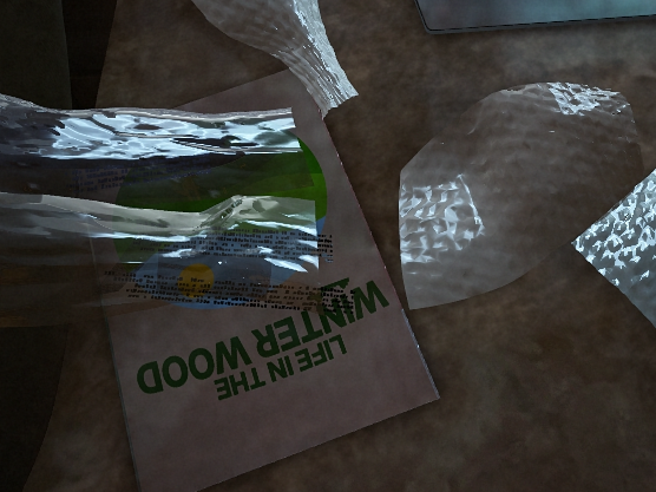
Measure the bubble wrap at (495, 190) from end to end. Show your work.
Real size ≈ 13.4 cm
Edge pixels: (401, 257), (626, 100)
Size in pixels = sqrt((626 - 401)^2 + (257 - 100)^2) = 274 px
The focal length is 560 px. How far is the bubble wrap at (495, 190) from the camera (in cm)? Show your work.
Depth = focal length * real size / size in pixels = 560 * 13.4 / 274 = 27.4 cm
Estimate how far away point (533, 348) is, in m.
0.29
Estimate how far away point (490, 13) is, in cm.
36.4
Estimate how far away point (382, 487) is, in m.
0.27
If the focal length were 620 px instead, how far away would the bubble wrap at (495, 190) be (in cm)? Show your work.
Depth = focal length * real size / size in pixels = 620 * 13.4 / 274 = 30.3 cm
